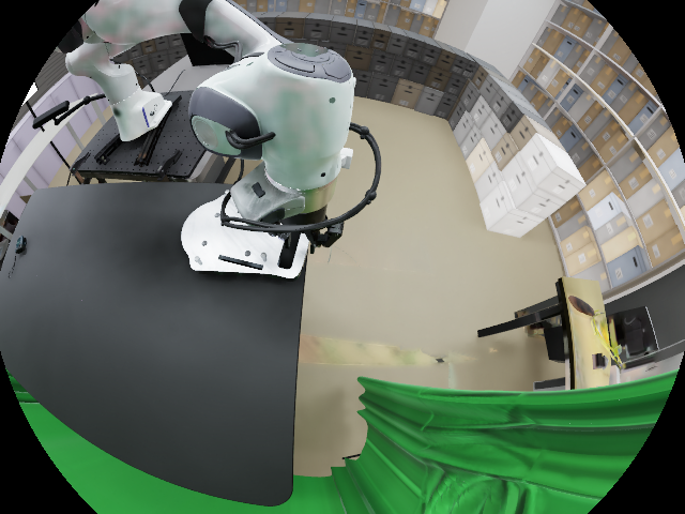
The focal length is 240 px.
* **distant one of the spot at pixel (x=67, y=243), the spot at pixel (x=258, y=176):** The spot at pixel (x=67, y=243).
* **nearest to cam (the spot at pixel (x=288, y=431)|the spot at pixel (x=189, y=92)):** The spot at pixel (x=288, y=431).
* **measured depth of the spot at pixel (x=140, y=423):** 28.2 cm.
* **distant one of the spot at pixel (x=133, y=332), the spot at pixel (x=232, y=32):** The spot at pixel (x=133, y=332).
